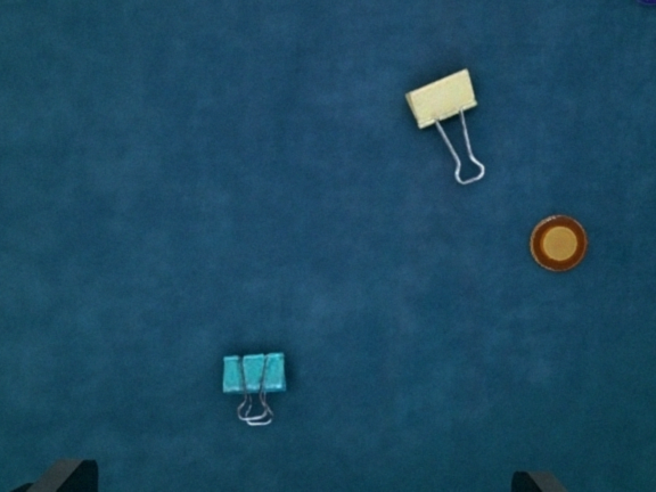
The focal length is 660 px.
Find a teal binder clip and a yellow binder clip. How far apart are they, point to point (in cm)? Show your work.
Teal binder clip: at (248, 367), depth ≈ 35.2 cm
Yellow binder clip: at (433, 99), depth ≈ 34.0 cm
Difference in the image plane ≈ 16.9 cm
Depth difference = 35.2 - 34.0 = 1.2 cm
Total distance = sqrt(difference in the image plane^2 + depth difference^2) = sqrt(16.9^2 + 1.2^2) = 16.9 cm
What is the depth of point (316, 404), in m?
0.362
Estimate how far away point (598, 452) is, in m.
0.366
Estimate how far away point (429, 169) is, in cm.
35.4
